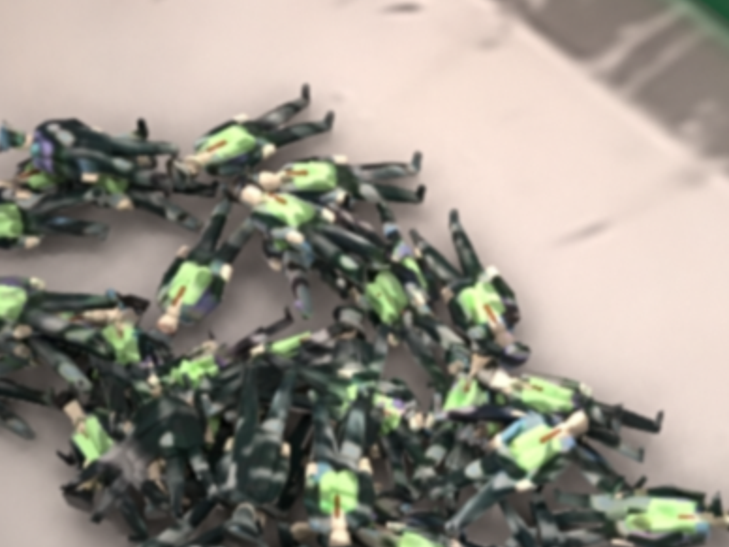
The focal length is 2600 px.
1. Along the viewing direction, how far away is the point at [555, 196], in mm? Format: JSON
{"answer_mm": 519}
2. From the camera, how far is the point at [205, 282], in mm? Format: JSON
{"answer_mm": 511}
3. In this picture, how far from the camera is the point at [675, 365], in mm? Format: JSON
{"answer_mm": 494}
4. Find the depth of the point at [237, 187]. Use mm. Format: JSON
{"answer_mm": 510}
